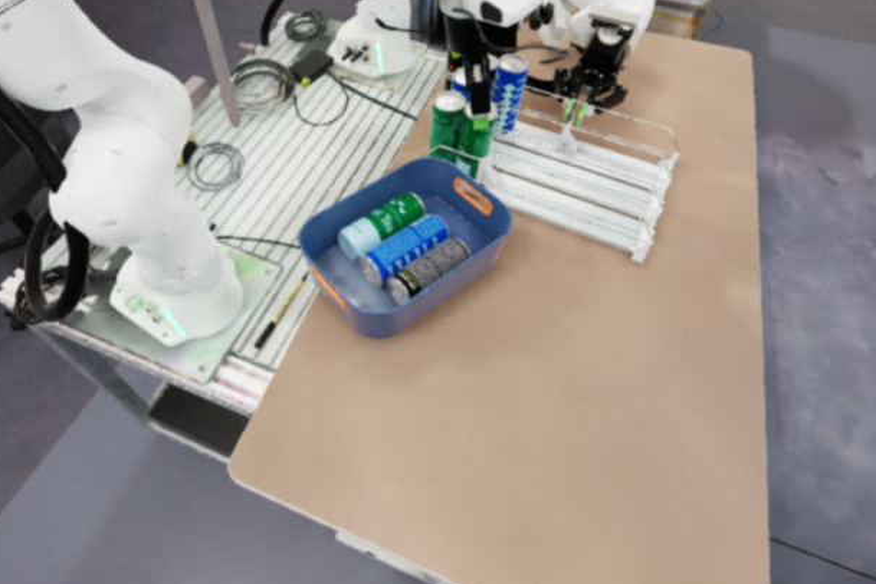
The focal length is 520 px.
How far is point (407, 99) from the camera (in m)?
1.282
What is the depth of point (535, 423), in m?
0.655
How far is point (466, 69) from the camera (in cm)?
73.2
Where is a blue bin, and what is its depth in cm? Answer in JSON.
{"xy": [338, 275], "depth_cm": 78.2}
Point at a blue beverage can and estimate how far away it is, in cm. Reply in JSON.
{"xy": [517, 75], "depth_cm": 87.5}
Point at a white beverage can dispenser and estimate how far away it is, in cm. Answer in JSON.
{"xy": [558, 180], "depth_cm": 90.3}
